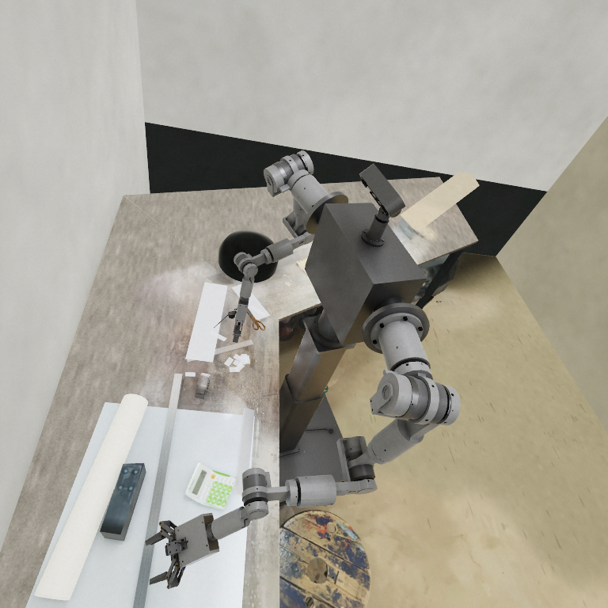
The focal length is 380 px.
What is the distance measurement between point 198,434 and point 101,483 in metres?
0.35

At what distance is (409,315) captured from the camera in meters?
0.92

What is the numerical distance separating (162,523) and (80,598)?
1.212 feet

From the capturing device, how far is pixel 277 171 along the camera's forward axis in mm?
1248

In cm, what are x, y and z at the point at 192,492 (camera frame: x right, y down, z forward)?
(-37.4, 63.5, 129.3)

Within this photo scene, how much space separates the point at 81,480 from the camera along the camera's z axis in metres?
1.27

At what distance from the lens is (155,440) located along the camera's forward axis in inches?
55.47

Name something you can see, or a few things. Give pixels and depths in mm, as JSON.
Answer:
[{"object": "wide white strip", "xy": [203, 326], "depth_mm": 1785}, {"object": "long light grey strip", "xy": [243, 465], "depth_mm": 1418}, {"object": "long steel ruler", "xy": [153, 518], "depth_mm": 1245}, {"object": "long cream-white cylinder", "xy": [120, 440], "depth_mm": 1300}, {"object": "black battery", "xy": [131, 485], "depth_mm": 1212}]

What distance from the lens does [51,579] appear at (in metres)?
1.03

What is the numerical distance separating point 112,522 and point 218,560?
347 millimetres

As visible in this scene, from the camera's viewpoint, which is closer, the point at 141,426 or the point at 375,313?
the point at 375,313

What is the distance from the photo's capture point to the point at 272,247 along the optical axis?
5.088 ft

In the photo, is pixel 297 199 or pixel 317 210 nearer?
pixel 317 210

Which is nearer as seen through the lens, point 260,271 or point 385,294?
point 385,294

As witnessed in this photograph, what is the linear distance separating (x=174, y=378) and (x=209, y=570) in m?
0.69

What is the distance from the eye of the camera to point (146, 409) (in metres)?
1.48

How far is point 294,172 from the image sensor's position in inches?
49.59

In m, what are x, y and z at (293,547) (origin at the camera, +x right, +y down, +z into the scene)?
(-0.041, 0.943, 1.488)
